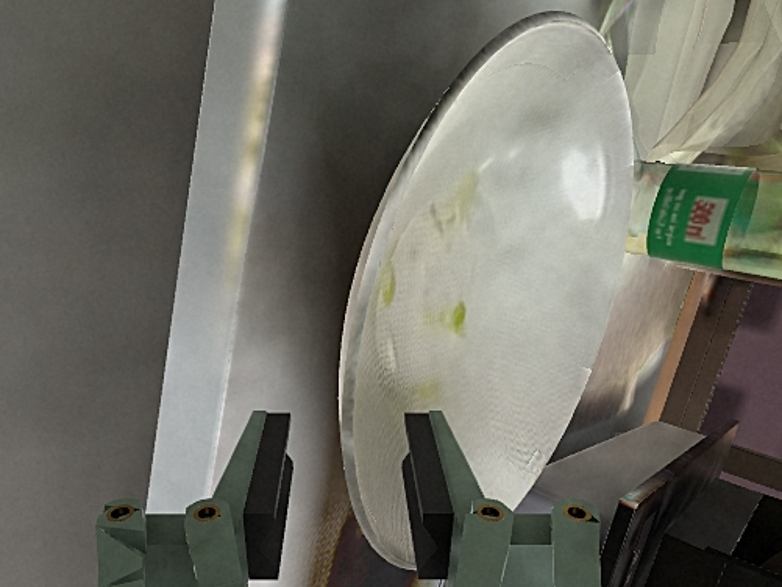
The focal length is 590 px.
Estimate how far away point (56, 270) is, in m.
0.739
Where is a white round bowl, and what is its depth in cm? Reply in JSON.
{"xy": [533, 192], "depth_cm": 31.1}
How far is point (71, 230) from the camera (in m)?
0.736
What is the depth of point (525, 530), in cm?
13.5
